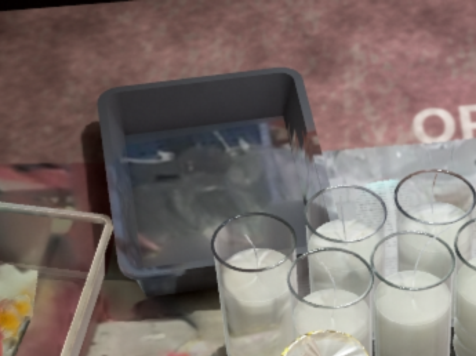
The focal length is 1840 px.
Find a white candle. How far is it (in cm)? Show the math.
Position in the image: (422, 300)
Edges: (374, 311), (451, 308)
Apparent size = √((451 - 374)² + (311 - 308)²) = 77 px
True size ≈ 7.4 cm
Depth = focal length × true size / apparent size = 1840 × 7.4 / 77 = 176.8 cm
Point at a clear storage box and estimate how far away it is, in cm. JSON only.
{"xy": [20, 239], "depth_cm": 194.1}
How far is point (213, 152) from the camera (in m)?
2.08
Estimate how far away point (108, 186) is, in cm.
197.1
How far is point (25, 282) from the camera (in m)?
1.92
